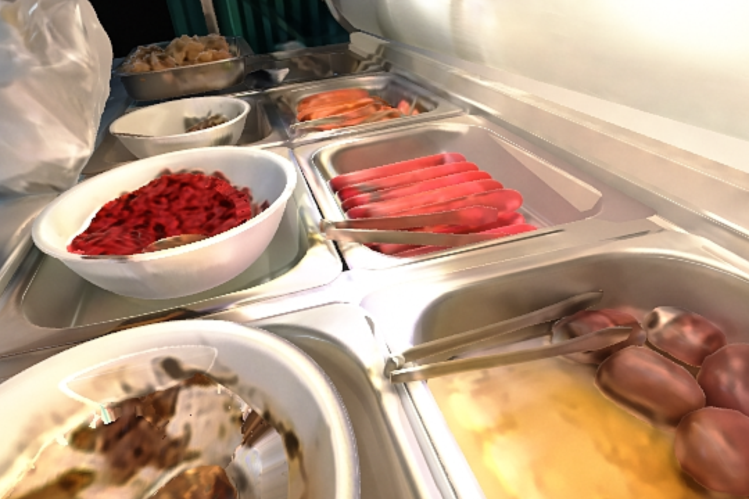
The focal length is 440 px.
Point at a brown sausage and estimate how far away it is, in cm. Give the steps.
Pixel: (656, 377)
Edges: (635, 415), (667, 359)
Apparent size = sqrt((667 - 635)^2 + (415 - 359)^2) = 64 px
Physical size ≈ 4.1 cm
Distance from the camera = focal length * physical size / apparent size = 440 * 4.1 / 64 = 28.2 cm
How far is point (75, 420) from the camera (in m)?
0.27
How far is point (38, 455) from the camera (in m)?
0.25
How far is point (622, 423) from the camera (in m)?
0.28
